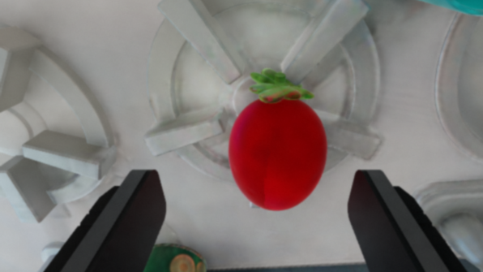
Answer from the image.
Looking at the image, does the tap handle at (472, 250) sit to the right of the end effector? -> yes
Sideways, where's the red toy strawberry at (262, 164) compared to the fingertips in cm? Leave out the unit. Positive means right. -> 0.2
Are my fingertips within 4 centimetres of the surface at (310, 153)? -> yes
To aim at the surface at (54, 241), must I shift up or down in what my camera sees? -> down
